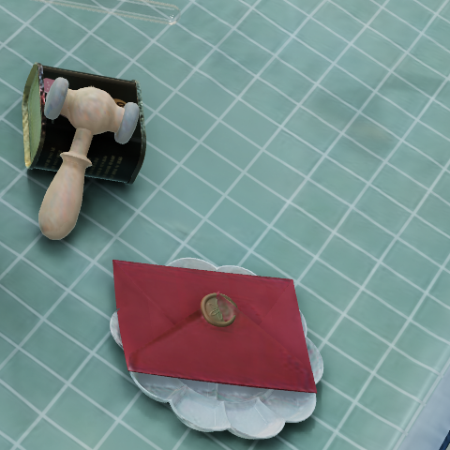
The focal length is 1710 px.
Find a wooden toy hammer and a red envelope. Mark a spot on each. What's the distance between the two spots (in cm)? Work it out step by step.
Wooden toy hammer: at (95, 118), depth: about 140.0 cm
Red envelope: at (177, 323), depth: about 137.8 cm
Offset in the image plane: about 18.1 cm
Depth offset = 140.0 - 137.8 = 2.2 cm
Total distance = sqrt(offset in the image plane^2 + depth offset^2) = sqrt(18.1^2 + 2.2^2) = 18.2 cm
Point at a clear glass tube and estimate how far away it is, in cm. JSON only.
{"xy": [115, 0], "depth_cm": 158.7}
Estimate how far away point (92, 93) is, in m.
1.40
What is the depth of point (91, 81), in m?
1.47
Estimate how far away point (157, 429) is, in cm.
133.7
